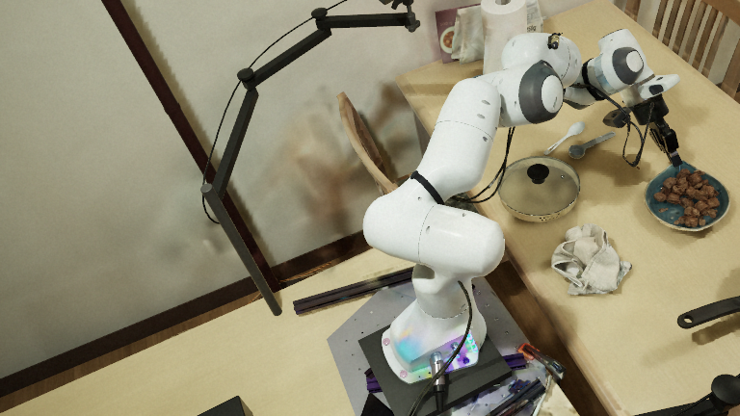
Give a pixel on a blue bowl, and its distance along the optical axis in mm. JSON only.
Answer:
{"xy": [725, 207], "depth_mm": 1466}

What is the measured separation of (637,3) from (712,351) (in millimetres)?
1324

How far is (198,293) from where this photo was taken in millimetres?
2511

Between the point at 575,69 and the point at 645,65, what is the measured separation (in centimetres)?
32.0

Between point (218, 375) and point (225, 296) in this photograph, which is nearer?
point (218, 375)

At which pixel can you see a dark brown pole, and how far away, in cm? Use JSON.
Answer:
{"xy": [119, 19], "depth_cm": 145.1}

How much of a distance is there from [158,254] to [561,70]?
1607 millimetres

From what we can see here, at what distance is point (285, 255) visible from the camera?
2.533 meters

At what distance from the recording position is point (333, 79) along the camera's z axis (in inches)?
80.52

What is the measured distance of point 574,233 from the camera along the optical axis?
1.508 m

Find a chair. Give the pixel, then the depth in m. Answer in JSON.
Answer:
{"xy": [728, 11], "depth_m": 1.867}

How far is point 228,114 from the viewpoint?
200.3 cm

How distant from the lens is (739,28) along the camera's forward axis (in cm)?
251.5

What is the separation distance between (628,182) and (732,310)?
0.453m

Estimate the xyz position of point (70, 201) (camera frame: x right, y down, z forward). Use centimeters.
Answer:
(-95.1, -2.0, 202.8)

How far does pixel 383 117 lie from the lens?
2.221 metres

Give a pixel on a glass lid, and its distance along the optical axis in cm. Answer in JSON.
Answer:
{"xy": [551, 177], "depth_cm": 160.7}

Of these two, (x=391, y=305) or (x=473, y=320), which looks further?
(x=391, y=305)

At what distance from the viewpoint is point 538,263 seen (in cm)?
151.0

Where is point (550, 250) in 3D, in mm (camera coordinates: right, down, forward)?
(432, 103, 1526)

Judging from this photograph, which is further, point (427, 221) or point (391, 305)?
point (391, 305)
